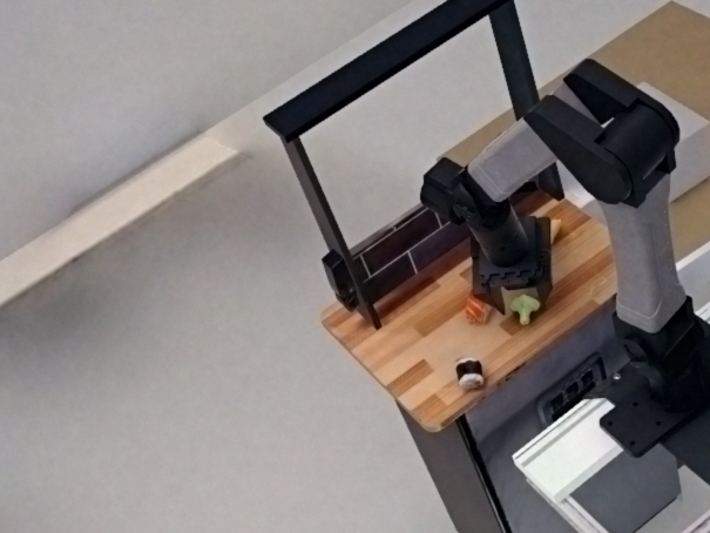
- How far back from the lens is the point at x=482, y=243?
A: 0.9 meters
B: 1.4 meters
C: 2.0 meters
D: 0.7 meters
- B: 1.4 meters
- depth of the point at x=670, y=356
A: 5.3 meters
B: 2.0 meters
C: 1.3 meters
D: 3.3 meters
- C: 1.3 meters
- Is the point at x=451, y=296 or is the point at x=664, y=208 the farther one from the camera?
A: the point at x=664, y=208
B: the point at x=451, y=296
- B: the point at x=451, y=296
